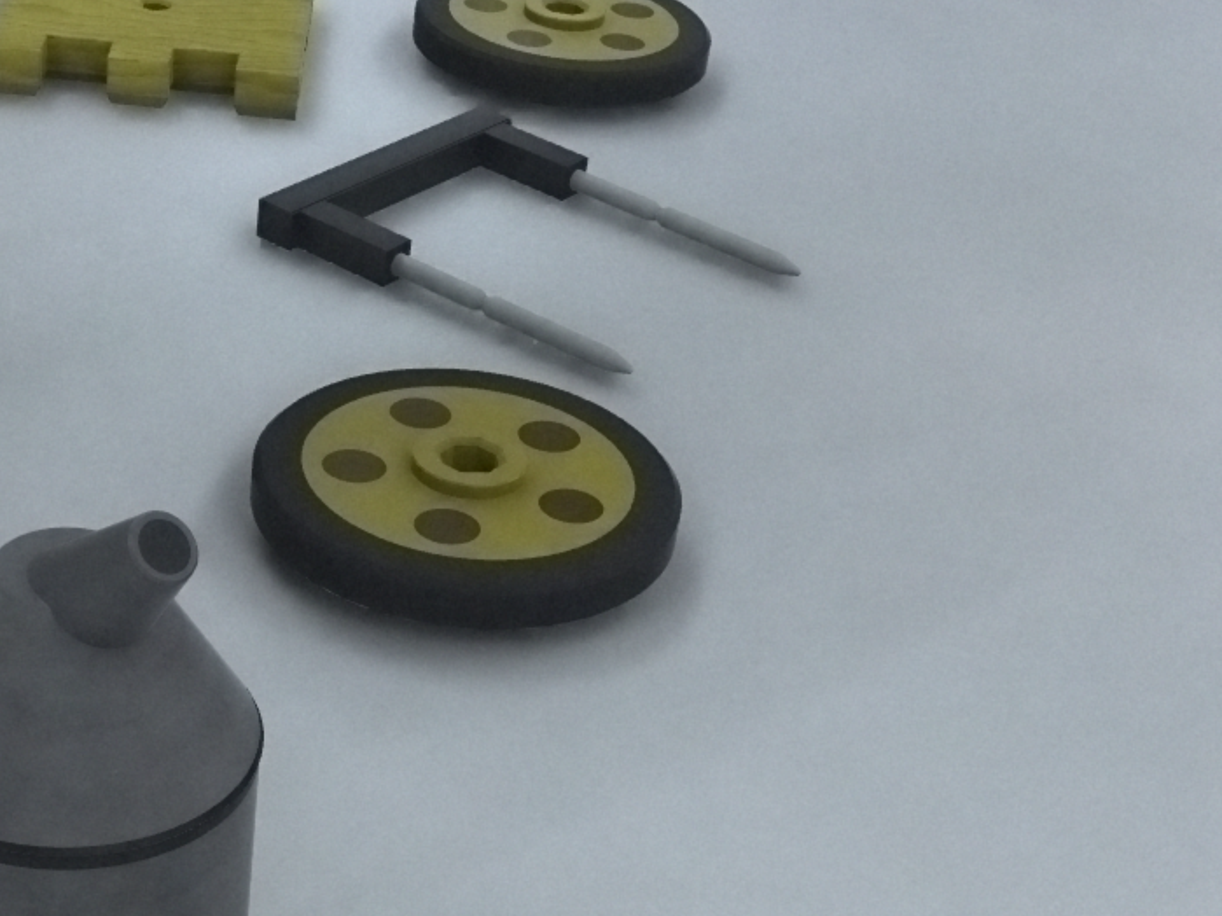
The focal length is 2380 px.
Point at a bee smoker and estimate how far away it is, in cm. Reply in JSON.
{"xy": [76, 705], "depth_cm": 24.9}
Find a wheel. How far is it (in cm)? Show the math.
Pixel: (406, 471)
Edges: (251, 475), (677, 523)
Size in pixels = √((677 − 251)² + (523 − 475)²) = 429 px
Real size ≈ 8.1 cm
Distance from the camera = focal length × real size / size in pixels = 2380 × 8.1 / 429 = 44.9 cm
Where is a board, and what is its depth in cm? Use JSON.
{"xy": [186, 48], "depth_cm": 60.0}
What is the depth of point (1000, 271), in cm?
56.3
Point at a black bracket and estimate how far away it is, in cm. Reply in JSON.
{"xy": [338, 226], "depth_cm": 53.0}
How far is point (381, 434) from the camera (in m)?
0.45
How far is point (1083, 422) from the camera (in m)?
0.51
